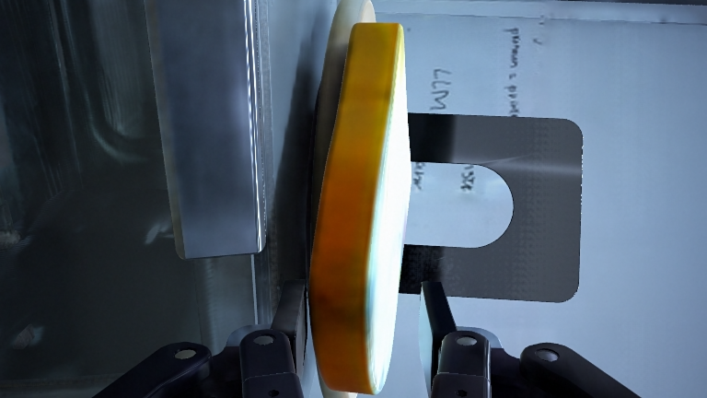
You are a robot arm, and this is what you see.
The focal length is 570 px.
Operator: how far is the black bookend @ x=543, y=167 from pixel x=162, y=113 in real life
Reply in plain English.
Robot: Estimated: 30.0cm.
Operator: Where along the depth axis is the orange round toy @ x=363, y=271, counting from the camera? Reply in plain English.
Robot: Looks like 17.7cm.
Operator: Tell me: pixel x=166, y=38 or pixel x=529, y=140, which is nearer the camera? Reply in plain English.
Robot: Going with pixel x=166, y=38.
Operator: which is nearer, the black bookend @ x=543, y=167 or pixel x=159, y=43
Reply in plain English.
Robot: pixel x=159, y=43
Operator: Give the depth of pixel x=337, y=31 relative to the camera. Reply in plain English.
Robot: Its depth is about 24.9cm.
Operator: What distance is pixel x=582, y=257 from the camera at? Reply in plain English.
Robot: Its depth is about 105.4cm.
